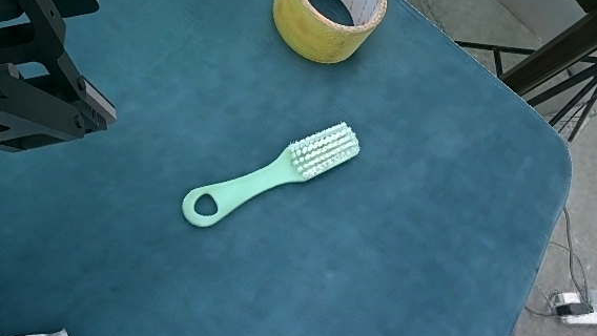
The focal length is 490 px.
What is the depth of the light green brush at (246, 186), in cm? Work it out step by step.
Physical size ≈ 15.9 cm
Endpoints: (185, 216), (355, 135)
Size in the image = √((355 − 185)² + (216 − 135)²) = 188 px
Depth = focal length × physical size / size in the image = 490 × 15.9 / 188 = 41.4 cm
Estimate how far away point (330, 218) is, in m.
0.42
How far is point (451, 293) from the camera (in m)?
0.44
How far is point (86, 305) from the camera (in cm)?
32.7
